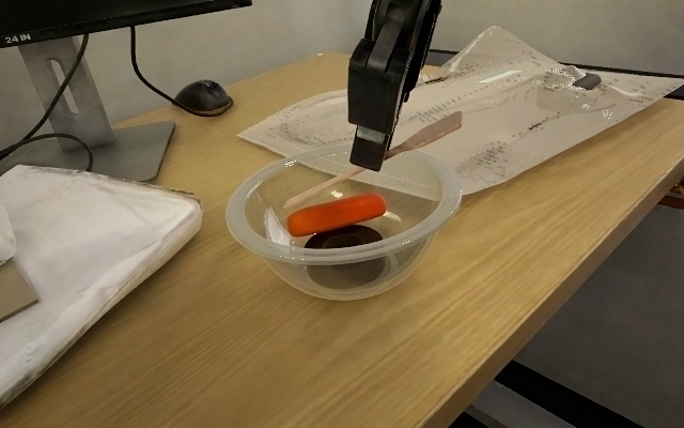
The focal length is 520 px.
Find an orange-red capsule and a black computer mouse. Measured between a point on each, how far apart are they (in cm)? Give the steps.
Orange-red capsule: at (359, 208), depth ≈ 43.4 cm
Black computer mouse: at (205, 95), depth ≈ 83.8 cm
Gap in the image plane ≈ 29.7 cm
Depth gap = 83.8 - 43.4 = 40.4 cm
Total distance = sqrt(gap in the image plane^2 + depth gap^2) = sqrt(29.7^2 + 40.4^2) = 50.1 cm
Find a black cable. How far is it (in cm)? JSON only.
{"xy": [20, 143], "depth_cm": 70.0}
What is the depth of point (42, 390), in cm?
36.2
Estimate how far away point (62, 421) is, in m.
0.336
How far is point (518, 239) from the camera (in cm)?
44.7
